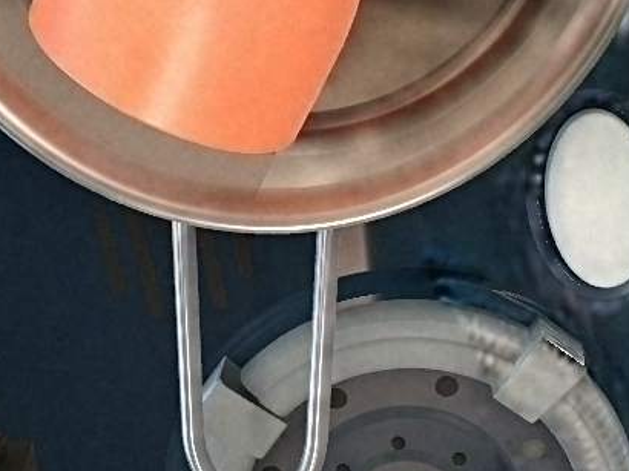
### Tell me: the spot at pixel 534,34 or the spot at pixel 125,243, which is nearer the camera? Use a full sentence.
Measured from the camera, the closer of the spot at pixel 534,34 and the spot at pixel 125,243 is the spot at pixel 534,34.

### Work out how far the spot at pixel 516,198 is from the camera's viewpoint. Use inches. Use a full sentence.
Measured from the camera, the spot at pixel 516,198 is 7.5 in away.

### Is the white stove button at 605,209 at less than 3.2 in from the camera?
No.

### Which is the more distant of the spot at pixel 378,413 and the spot at pixel 284,209? Use a full sentence.
Comparing the spot at pixel 284,209 and the spot at pixel 378,413, the more distant object is the spot at pixel 378,413.

### From the camera's point of view, is the spot at pixel 247,296 more than 10 in away?
No.

